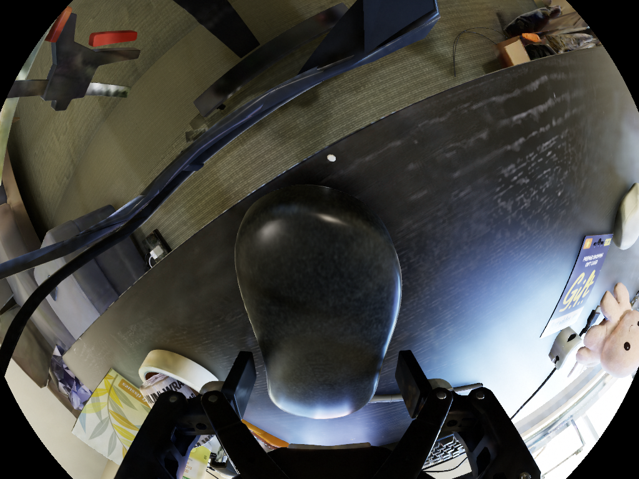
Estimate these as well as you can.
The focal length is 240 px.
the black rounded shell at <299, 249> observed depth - 8.3cm
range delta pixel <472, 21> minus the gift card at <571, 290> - 37.3cm
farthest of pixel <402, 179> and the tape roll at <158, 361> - the tape roll at <158, 361>
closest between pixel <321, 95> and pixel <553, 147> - pixel <553, 147>
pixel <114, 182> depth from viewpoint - 81.3cm
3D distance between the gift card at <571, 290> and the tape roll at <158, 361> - 43.1cm
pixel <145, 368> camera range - 16.0cm
